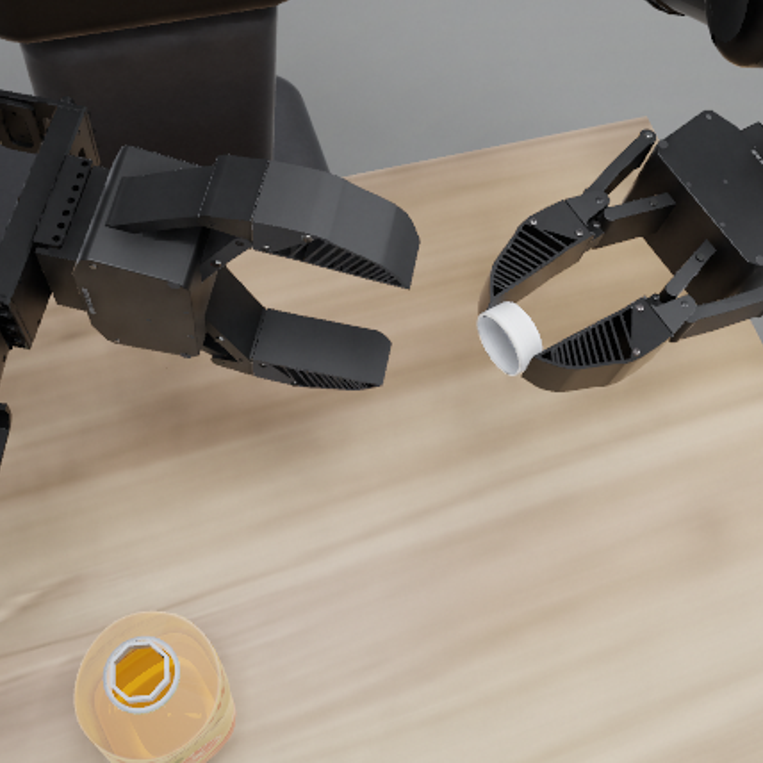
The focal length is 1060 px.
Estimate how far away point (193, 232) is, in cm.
41.3
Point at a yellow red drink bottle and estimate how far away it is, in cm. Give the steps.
Location: (161, 708)
Opposite edges: (74, 687), (229, 687)
Size in the image = 229 - 74 = 155 px
Real size ≈ 7.1 cm
Depth = focal length · real size / size in the image = 1060 · 7.1 / 155 = 48.6 cm
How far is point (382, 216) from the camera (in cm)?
39.9
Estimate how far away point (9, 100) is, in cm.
44.2
